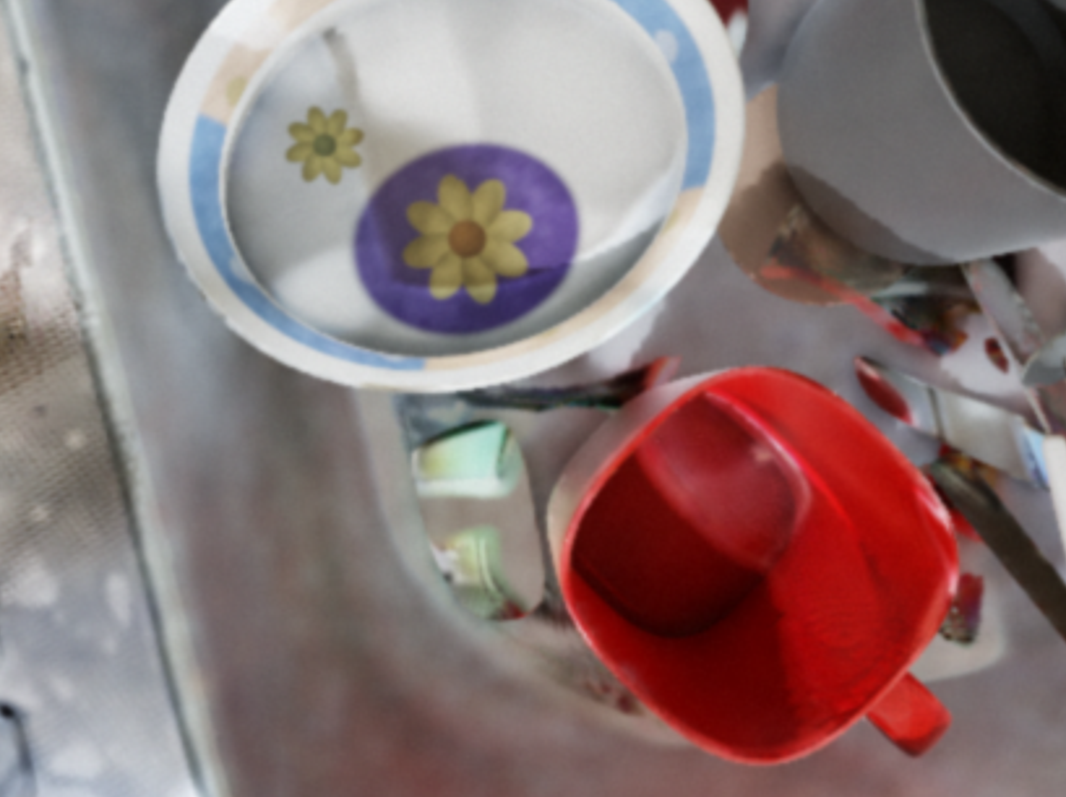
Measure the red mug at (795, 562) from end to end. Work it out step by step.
Actual size: about 11.5 cm
Edge pixels: (557, 576), (958, 554)
Apparent size = sqrt((958 - 557)^2 + (576 - 554)^2) = 402 px
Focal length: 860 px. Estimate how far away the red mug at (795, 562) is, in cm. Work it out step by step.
Distance from the camera = focal length * actual size / apparent size = 860 * 11.5 / 402 = 24.6 cm
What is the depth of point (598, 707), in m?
0.297
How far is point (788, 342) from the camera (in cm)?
30.7
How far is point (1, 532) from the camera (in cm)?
16.4
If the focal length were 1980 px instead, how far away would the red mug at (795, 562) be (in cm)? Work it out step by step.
Distance from the camera = focal length * actual size / apparent size = 1980 * 11.5 / 402 = 56.6 cm
